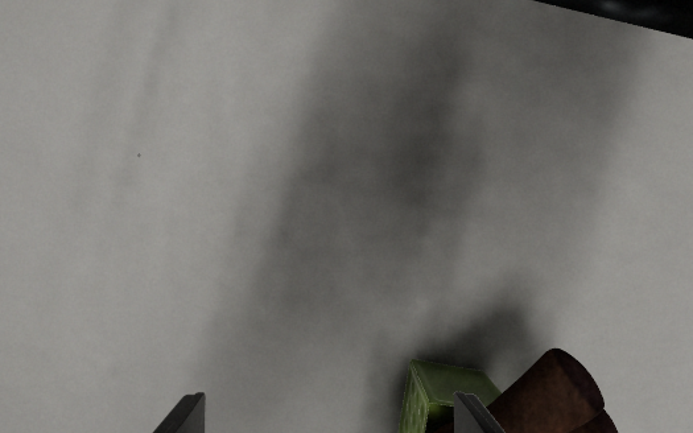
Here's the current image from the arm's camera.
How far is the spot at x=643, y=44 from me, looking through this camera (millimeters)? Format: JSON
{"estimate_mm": 251}
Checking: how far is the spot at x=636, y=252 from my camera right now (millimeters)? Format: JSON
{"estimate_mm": 263}
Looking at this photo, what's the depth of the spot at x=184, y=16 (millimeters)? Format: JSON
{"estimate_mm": 240}
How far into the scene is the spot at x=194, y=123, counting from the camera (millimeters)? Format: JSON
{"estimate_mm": 247}
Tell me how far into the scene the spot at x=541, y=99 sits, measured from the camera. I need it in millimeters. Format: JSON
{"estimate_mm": 252}
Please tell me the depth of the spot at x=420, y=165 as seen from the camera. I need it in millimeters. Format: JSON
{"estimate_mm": 254}
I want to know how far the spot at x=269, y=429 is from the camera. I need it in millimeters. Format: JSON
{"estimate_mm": 268}
